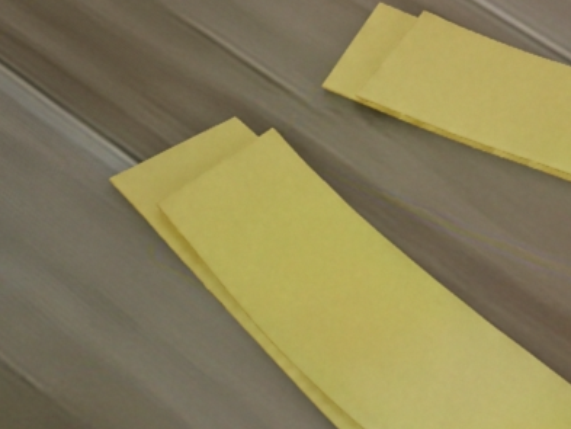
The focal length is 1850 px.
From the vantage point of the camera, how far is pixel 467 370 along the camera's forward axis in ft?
1.68

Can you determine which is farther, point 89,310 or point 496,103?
point 496,103

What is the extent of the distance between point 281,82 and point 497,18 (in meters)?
0.08

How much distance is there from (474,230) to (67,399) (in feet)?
0.45

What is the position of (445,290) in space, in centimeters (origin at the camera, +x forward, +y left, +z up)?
(53.2, -4.6, -2.2)

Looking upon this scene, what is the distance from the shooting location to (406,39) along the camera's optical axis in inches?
23.90

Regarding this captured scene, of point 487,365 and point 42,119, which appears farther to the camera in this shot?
point 42,119

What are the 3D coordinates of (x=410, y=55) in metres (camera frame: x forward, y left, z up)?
(0.602, -0.041, 0.051)

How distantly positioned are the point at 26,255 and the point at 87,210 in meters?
0.03

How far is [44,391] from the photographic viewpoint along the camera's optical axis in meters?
0.50

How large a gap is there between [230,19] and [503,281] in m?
0.14

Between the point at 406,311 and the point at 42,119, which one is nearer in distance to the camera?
the point at 406,311

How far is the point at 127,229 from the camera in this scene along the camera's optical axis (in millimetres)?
544

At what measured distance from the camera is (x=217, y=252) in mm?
535

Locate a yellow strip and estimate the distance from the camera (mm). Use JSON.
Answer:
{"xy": [294, 231], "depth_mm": 543}

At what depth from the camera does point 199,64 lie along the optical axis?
59.7 cm

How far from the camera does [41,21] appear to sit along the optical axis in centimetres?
60.6

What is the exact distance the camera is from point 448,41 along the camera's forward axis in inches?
24.03
